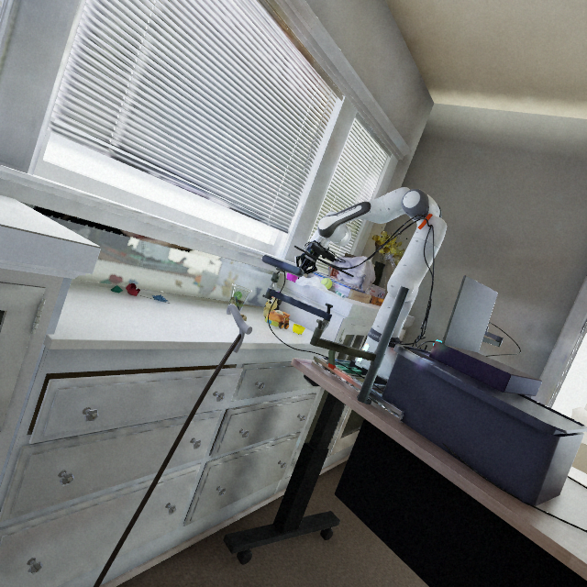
**At what distance from the camera does the drawer at pixel [128, 451] appear (inches)?**
45.3

**Is the large dark box at pixel [536, 432] less than 21 inches out from the lens? (yes/no)**
No.

**What's the depth of pixel [534, 192] in this frame (inches)?**
100.3

**Work out how far pixel [352, 435] is from the camera's viewpoint. (in inches)**
108.7

**In this picture, how far from the camera is pixel [187, 348] (inches)?**
46.2

**Could you tell me how far apart the drawer at pixel [128, 451] and pixel [266, 414] really are (inches)?**
25.3

**Which is farther away in this picture, pixel [409, 18] or pixel [266, 414]?**
pixel [409, 18]

**What's the range from the camera to pixel [69, 530] (inches)?**
42.8

